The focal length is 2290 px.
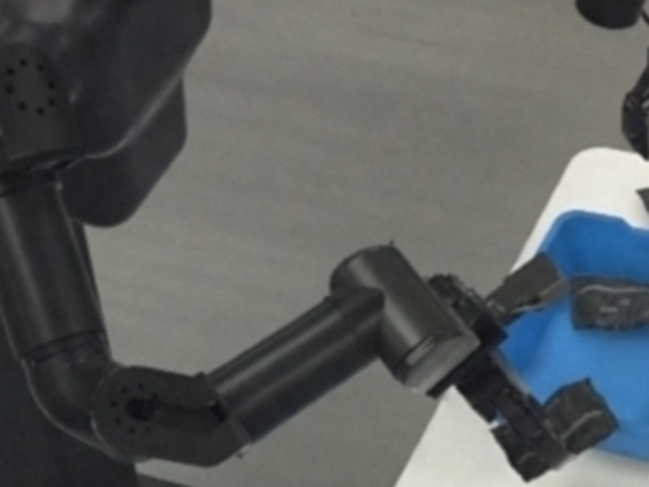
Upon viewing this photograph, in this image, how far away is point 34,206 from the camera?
2.032m

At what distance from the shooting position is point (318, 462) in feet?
11.625

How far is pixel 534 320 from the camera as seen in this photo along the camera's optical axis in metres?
2.598

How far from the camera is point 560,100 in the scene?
4165 mm

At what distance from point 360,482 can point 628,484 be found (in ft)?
3.612

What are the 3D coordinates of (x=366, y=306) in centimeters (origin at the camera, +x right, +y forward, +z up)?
(3.8, 204.6, -5.6)

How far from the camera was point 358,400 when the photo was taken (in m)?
3.637

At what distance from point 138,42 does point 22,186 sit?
228 millimetres

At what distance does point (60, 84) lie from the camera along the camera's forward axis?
2.055 m

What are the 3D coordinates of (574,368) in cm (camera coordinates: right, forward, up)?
(28.2, 257.8, -14.1)

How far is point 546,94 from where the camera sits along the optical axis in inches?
164.67

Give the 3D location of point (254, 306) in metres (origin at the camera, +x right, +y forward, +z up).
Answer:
(-0.117, 3.829, -0.105)

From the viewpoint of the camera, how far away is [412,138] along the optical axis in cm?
412.5

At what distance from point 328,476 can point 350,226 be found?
1.928 feet

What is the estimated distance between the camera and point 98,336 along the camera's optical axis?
6.689ft
